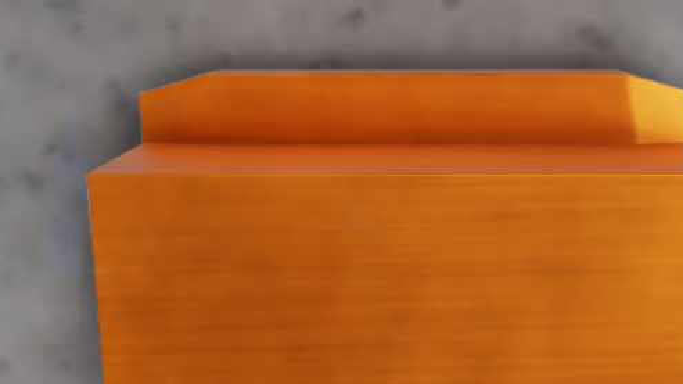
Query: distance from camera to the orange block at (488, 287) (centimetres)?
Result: The orange block at (488, 287) sits about 10.9cm away.
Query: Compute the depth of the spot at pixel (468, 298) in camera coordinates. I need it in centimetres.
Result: The camera is 11.0cm from the spot at pixel (468, 298).
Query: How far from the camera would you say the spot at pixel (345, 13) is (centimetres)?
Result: 13.0cm or so.
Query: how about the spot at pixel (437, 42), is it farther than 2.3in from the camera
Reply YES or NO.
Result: YES
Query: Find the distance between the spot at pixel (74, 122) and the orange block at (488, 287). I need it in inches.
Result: They're about 2.1in apart.
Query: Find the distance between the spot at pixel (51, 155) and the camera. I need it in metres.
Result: The spot at pixel (51, 155) sits about 0.137m away.
